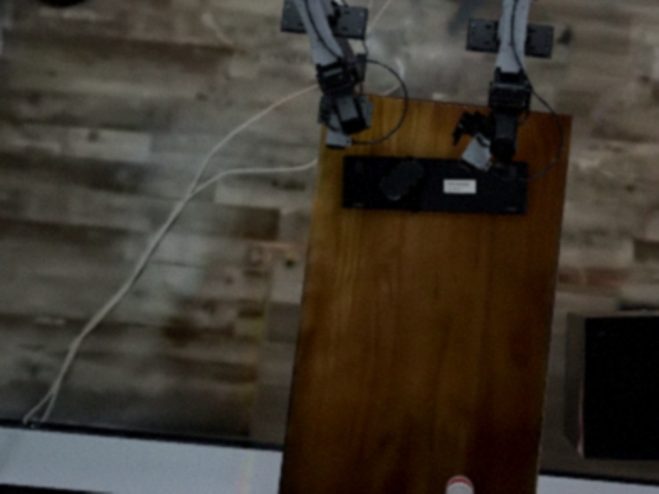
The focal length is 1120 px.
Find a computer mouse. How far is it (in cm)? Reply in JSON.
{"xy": [397, 185], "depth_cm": 265.1}
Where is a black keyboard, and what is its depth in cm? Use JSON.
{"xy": [469, 195], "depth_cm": 268.0}
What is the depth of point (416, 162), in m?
2.642
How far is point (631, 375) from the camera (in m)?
2.898
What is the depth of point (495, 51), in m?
2.736
